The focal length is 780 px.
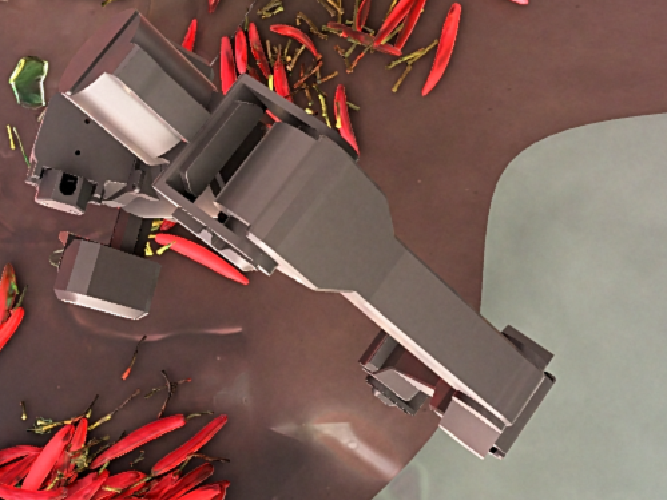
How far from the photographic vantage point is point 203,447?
92.7cm

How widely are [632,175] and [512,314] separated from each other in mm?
232

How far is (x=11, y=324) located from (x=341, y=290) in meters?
0.658

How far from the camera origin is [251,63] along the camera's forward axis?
39.02 inches

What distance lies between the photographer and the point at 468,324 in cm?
44.2

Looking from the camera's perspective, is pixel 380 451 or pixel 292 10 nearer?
pixel 380 451

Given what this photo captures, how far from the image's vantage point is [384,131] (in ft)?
3.231

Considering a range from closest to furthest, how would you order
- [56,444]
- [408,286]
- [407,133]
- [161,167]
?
1. [408,286]
2. [161,167]
3. [56,444]
4. [407,133]

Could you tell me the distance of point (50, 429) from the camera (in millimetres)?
917

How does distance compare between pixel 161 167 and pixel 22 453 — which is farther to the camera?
pixel 22 453

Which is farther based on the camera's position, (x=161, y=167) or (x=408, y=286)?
(x=161, y=167)

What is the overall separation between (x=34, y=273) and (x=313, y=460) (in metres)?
0.407

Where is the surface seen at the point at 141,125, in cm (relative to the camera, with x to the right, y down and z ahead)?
(-9.7, -6.3, 38.8)

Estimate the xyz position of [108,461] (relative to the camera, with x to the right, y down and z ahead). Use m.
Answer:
(-0.261, 0.246, 0.910)

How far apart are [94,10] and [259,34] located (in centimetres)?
22.0

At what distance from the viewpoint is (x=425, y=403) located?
3.093 ft

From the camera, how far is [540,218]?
974mm

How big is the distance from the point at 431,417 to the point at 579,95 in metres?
0.445

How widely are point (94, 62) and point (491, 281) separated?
67.2 cm

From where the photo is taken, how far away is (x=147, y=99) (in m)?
0.372

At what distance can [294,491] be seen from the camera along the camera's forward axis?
0.924 meters

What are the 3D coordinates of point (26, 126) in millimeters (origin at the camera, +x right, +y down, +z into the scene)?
(-391, -157, 970)

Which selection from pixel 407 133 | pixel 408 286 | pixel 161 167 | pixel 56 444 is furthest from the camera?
pixel 407 133
